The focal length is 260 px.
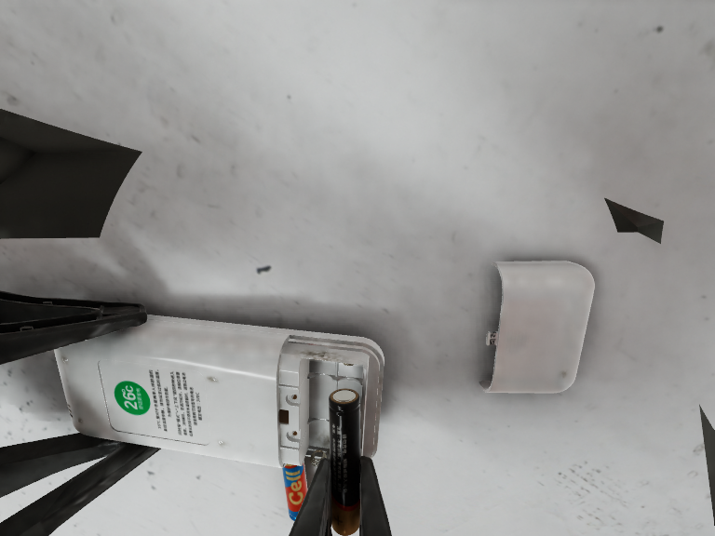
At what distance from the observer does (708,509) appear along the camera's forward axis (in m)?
0.13

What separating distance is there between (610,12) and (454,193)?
6.8cm

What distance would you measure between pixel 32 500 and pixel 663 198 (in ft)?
1.08

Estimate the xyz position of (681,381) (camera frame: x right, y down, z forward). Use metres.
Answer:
(0.137, 0.048, 0.112)

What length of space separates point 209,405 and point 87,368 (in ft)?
0.16

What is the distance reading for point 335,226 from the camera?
0.10 meters

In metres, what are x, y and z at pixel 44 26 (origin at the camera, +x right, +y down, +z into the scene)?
(-0.105, -0.081, 0.088)

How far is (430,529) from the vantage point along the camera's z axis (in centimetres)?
13.9

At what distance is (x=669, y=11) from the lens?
8.1cm

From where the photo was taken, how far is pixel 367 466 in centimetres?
8.3

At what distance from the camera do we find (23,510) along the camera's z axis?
0.09 metres

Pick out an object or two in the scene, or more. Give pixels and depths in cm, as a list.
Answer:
- battery (349, 473): 8.3 cm

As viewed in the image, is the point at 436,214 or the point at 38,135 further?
the point at 436,214

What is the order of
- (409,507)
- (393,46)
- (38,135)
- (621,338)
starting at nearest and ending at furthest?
(38,135) < (393,46) < (621,338) < (409,507)

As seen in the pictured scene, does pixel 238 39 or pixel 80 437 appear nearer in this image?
pixel 238 39

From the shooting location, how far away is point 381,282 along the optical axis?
0.11m

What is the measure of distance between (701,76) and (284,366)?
16.5 cm

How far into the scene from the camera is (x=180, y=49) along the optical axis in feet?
0.29
